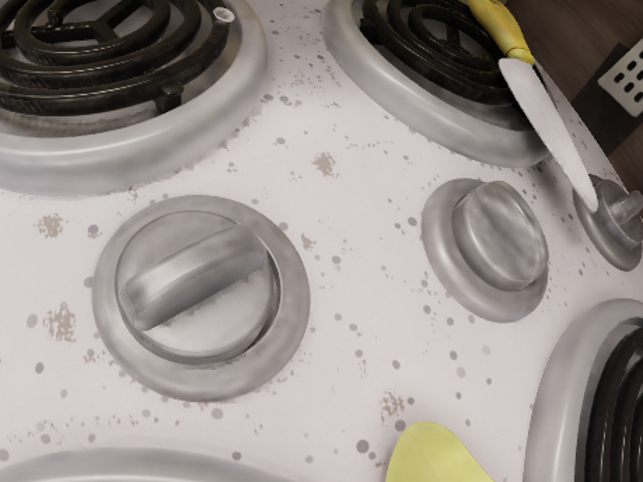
Is the hanging slotted spatula at (x=639, y=84) nearer the camera than point (x=80, y=62) is? Reply YES or NO.
NO
Distance of the stove knob at (x=224, y=269) from camera < 0.11 metres? Reply YES or NO.
YES
Estimate how far point (x=507, y=391) lies from point (x=187, y=17) in the physical scene.
0.159 metres
how far away is the yellow handled knife at (x=507, y=34) from the camera in this shot
0.168 metres
What's the depth of point (x=507, y=391) in this frame?
0.108 metres
Tell me the distance from the camera to point (x=423, y=67).
0.148 metres
